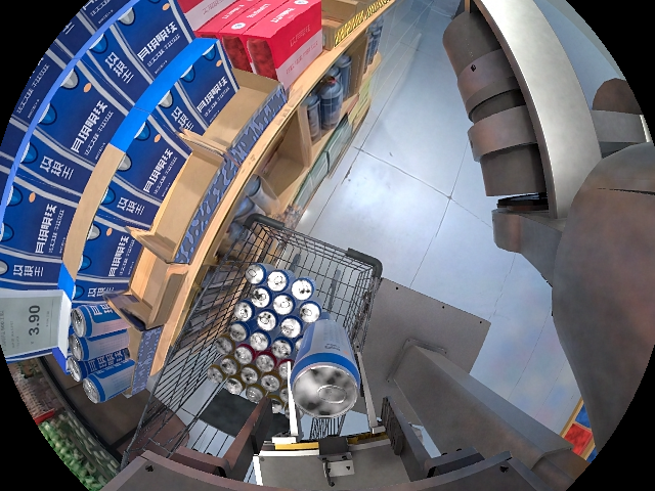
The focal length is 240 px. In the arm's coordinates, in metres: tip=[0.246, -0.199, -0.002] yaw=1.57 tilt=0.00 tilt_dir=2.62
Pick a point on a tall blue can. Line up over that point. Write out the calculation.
Tall blue can: at (328, 390)
Going straight down, the gripper lands at: (327, 395)
Error right in the picture ~ 0.000 m
Error up in the picture ~ 0.006 m
Picture right, in the arm's axes = (cos(yaw), sin(yaw)) = (cos(1.57), sin(1.57)) = (0.001, 1.000)
Picture up, in the arm's axes = (-sin(yaw), cos(yaw)) = (-1.000, 0.001)
Move = error right * picture right + error up * picture up = 0.000 * (0.001, 1.000) + 0.006 * (-1.000, 0.001) = (-0.006, 0.000) m
Target = tip + move = (0.246, -0.199) + (-0.006, 0.000) = (0.240, -0.199) m
Length of the move = sqrt((-0.006)**2 + 0.000**2) = 0.006 m
Lined up to begin with (within 0.02 m)? 0.006 < 0.02, so yes
